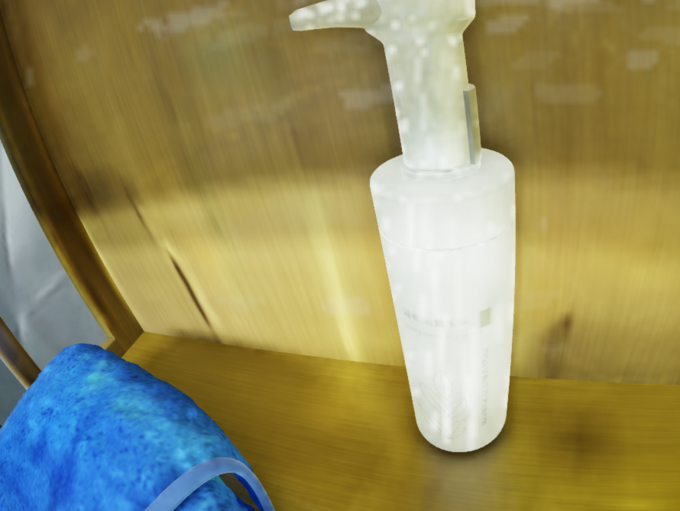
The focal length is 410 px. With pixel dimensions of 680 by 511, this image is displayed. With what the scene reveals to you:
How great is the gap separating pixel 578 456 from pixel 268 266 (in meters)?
0.20

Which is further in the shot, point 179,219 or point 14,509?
point 179,219

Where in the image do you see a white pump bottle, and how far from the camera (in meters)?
(465, 352), 0.146 meters

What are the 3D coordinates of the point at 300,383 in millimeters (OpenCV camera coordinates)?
(-26, 81, 255)

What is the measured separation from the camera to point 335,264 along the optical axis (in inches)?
8.64

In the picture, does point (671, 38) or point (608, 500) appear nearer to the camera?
point (671, 38)

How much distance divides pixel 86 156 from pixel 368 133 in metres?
0.20

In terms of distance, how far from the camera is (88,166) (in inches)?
9.90

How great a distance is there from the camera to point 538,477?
0.527 feet

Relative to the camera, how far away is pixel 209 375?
0.923 feet

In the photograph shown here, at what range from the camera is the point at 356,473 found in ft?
0.63

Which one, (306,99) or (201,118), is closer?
(306,99)

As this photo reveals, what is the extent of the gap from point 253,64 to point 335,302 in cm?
13.6

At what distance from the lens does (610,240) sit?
5.99 inches

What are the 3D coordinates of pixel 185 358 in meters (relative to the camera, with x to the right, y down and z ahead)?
(-0.124, 0.078, 0.304)

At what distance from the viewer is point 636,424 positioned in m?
0.16

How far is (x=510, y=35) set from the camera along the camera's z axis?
0.416ft

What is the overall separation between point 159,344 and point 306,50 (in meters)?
0.27
